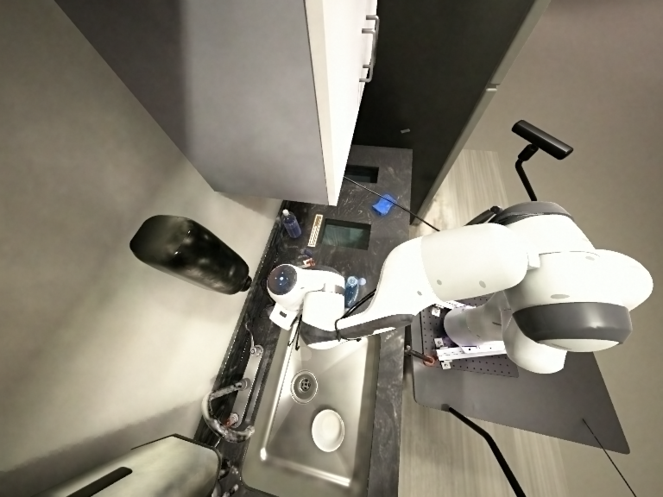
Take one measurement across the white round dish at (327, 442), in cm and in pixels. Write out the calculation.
Real size ~ 12.0 cm
Edge pixels: (311, 430), (344, 430)
Size in the image = 344 - 311 = 33 px
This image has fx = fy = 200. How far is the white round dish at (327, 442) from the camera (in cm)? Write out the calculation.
Depth = focal length * real size / size in the image = 200 * 12.0 / 33 = 72.7 cm
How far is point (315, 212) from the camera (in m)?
1.05
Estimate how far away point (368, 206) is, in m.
1.05
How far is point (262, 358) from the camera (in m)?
0.77
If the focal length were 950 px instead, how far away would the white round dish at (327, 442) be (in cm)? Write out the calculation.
Depth = focal length * real size / size in the image = 950 * 12.0 / 33 = 345.5 cm
